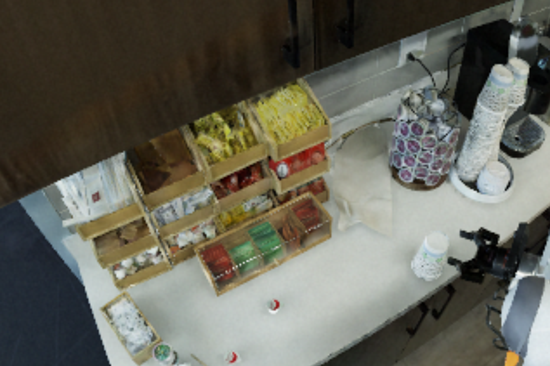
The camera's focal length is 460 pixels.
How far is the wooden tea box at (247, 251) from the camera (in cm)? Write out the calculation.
Real size: about 36.4 cm
Edge pixels: (204, 273), (327, 211)
Size in pixels = sqrt((327 - 204)^2 + (273 - 211)^2) = 138 px
Depth = focal length * real size / size in pixels = 460 * 36.4 / 138 = 121.3 cm
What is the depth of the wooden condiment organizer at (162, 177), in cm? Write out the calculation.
Real size: about 52.5 cm
Edge pixels: (91, 246), (267, 138)
Size in pixels = sqrt((267 - 91)^2 + (246 - 138)^2) = 206 px
Depth = focal length * real size / size in pixels = 460 * 52.5 / 206 = 117.2 cm
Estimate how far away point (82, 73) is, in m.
0.590
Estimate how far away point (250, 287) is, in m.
1.192
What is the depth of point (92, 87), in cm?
61.2
